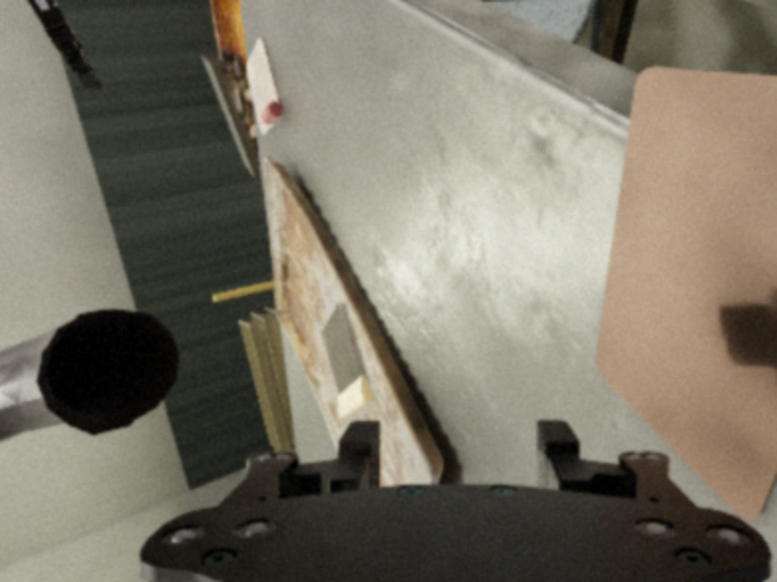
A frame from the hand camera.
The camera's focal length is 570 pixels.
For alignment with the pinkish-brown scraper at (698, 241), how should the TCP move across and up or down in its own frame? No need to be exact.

8 centimetres right, then 6 centimetres up

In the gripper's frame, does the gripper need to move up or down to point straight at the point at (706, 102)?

up

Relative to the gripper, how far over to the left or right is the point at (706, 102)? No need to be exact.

8 centimetres right

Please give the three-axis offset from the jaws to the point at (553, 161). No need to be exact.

4 centimetres right, then 9 centimetres up, then 10 centimetres forward

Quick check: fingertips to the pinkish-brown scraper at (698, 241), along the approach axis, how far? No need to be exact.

approximately 4 centimetres

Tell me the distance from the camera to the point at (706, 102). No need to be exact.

approximately 18 centimetres

